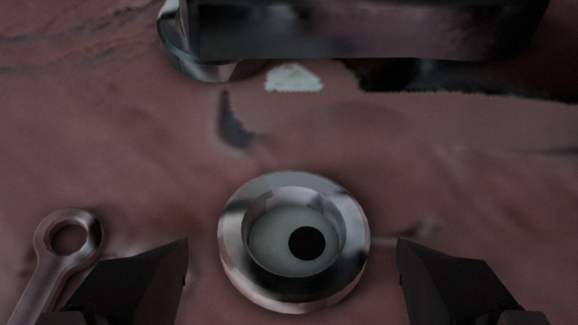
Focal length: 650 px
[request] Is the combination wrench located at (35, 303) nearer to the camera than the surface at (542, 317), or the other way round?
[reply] the surface at (542, 317)
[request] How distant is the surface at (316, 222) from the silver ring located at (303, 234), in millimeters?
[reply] 6 millimeters
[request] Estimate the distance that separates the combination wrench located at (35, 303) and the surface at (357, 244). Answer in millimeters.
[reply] 82 millimeters
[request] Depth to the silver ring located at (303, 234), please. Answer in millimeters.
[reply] 175 millimeters
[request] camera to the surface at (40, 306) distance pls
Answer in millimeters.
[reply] 163 millimeters
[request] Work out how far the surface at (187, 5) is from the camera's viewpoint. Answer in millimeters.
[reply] 177 millimeters
